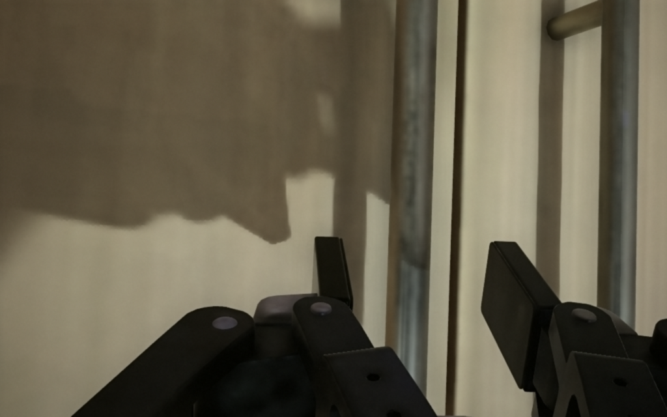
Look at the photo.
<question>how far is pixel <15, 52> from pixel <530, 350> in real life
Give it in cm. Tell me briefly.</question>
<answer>roughly 14.5 cm</answer>
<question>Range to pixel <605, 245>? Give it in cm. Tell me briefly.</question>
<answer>Estimated at 21.5 cm.</answer>
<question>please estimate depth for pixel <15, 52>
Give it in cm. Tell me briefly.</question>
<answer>The camera is 16.4 cm from pixel <15, 52>.</answer>
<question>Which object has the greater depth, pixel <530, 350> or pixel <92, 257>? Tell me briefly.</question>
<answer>The farther one is pixel <92, 257>.</answer>
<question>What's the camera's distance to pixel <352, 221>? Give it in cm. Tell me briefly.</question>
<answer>The depth is 20.7 cm.</answer>
